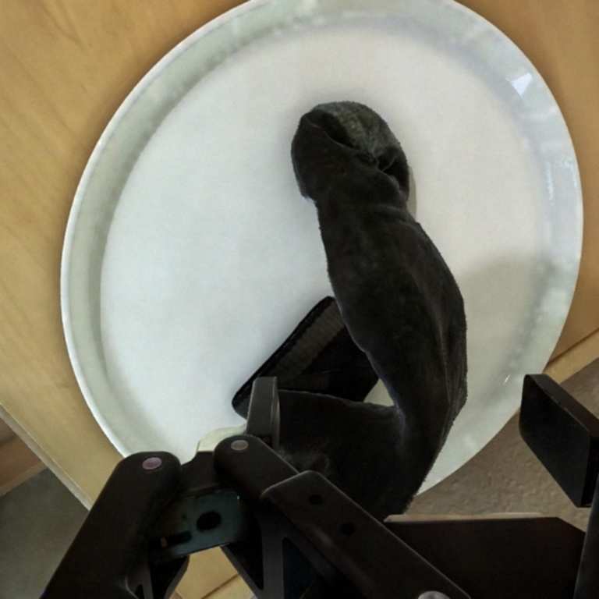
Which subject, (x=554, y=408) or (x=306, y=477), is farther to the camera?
(x=554, y=408)

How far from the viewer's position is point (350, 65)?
219mm

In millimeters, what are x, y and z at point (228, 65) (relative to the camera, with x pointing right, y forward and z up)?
(-29, 203, 95)

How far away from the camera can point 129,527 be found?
0.294ft

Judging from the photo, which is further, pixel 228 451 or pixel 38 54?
pixel 38 54

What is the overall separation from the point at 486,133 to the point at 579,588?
22.5cm

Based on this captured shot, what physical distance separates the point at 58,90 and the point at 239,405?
15.4 cm

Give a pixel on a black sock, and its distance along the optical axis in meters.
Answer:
[380, 241], 0.178 meters

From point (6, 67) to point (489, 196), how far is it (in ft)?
0.735

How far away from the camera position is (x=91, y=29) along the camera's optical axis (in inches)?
7.50

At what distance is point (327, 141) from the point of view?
184mm

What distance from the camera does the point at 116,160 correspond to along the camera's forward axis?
0.644ft

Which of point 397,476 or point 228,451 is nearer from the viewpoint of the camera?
point 228,451

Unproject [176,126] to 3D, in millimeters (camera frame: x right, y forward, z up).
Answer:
(-50, 204, 70)

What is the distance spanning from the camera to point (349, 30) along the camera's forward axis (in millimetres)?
215

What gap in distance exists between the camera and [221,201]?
0.219m

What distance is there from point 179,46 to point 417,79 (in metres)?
0.109

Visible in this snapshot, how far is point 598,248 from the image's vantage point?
0.309 metres
